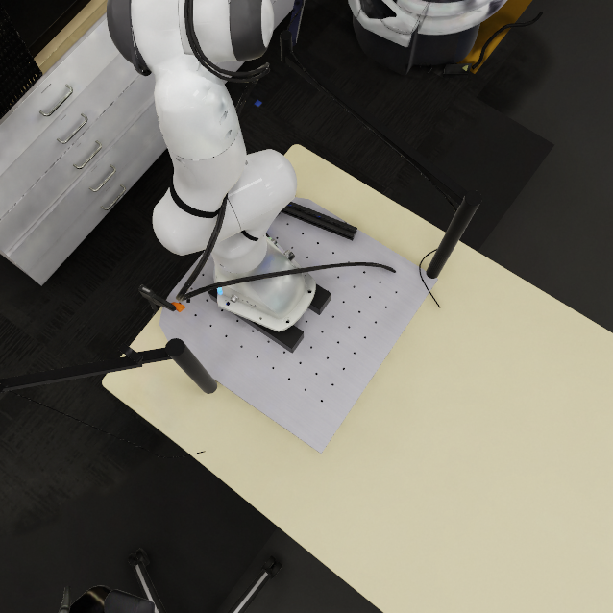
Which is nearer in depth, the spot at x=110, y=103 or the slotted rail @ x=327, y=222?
That would be the slotted rail @ x=327, y=222.

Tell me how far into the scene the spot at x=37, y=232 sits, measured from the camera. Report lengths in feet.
7.0 feet or so.

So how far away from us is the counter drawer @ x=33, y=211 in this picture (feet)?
About 6.8 feet from the camera.

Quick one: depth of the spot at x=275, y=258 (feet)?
The depth is 4.5 feet.

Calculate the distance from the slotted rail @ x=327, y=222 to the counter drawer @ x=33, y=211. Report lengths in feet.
I get 3.3 feet.

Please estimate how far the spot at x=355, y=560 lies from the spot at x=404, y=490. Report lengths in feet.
That's roughly 0.6 feet.

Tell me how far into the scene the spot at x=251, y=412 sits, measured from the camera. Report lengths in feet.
Its depth is about 4.8 feet.

